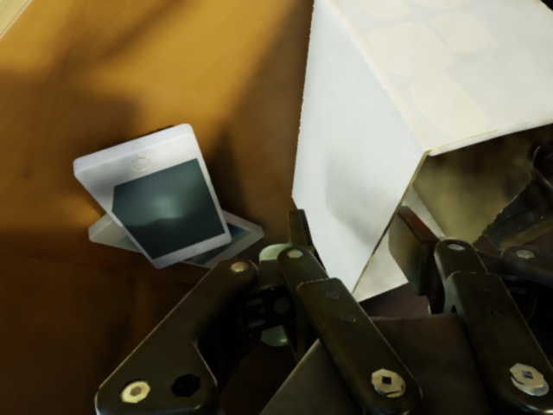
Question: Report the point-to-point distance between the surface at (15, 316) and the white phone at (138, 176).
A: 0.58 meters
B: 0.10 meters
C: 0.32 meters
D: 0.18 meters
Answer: B

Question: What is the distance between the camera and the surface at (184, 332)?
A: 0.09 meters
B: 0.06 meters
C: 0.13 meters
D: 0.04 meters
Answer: A

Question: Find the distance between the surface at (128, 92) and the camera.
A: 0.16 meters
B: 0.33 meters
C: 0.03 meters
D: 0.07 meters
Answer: A

